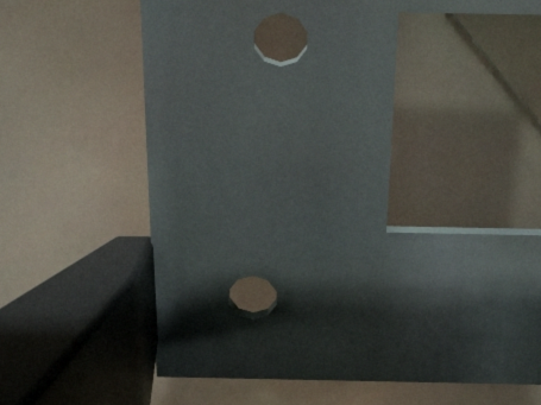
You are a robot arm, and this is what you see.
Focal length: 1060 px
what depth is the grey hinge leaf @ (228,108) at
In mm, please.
100 mm
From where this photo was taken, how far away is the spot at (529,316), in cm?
10.8 cm
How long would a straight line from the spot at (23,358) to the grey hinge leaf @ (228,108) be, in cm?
3.3 cm
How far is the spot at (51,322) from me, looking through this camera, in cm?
8.4 cm
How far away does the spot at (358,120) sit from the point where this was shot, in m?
0.100 m
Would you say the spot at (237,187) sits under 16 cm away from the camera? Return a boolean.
true
